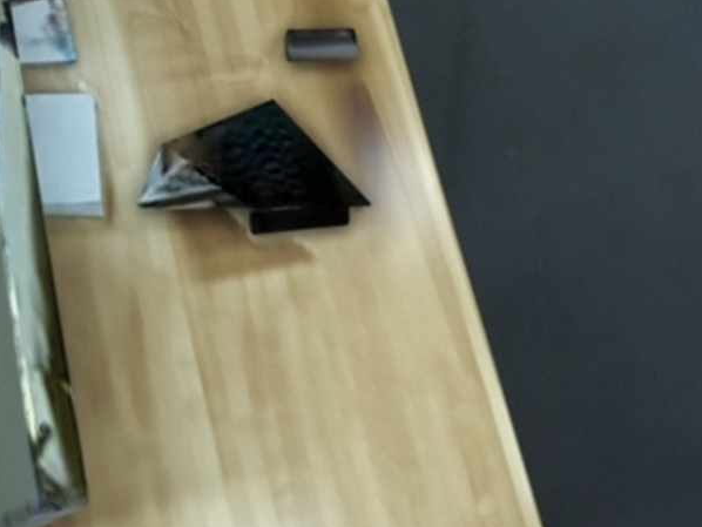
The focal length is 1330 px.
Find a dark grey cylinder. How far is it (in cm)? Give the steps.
Position in the image: (315, 51)
Edges: (285, 45), (356, 44)
Size in pixels = √((356 − 285)² + (45 − 44)²) = 71 px
Real size ≈ 9.5 cm
Depth = focal length × real size ÷ size in pixels = 1330 × 9.5 ÷ 71 = 178.0 cm
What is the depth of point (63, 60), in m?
1.74
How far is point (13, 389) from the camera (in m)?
1.24
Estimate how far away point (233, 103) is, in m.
1.77
